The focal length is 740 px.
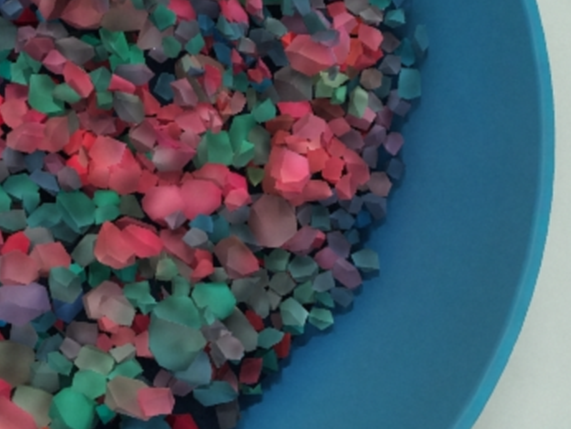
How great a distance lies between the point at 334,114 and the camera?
0.147m

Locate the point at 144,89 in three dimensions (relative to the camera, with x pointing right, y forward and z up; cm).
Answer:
(-2.6, 13.8, 2.3)

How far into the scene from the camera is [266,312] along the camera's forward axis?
142 millimetres

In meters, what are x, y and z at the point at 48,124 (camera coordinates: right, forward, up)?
(-0.042, 0.130, 0.016)

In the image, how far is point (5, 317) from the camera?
11.8cm

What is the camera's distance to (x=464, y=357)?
0.117m

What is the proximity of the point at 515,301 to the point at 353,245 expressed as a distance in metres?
0.039

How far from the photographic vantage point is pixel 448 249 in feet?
0.438

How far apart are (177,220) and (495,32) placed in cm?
6.6

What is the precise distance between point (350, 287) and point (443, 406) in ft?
0.116

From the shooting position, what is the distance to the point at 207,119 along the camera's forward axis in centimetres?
14.1

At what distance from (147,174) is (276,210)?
0.99 inches

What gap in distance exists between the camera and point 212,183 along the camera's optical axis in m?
0.137

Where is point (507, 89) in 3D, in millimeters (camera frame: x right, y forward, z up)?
(39, 132, 22)

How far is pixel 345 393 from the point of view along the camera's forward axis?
0.130 metres

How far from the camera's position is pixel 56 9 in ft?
0.430
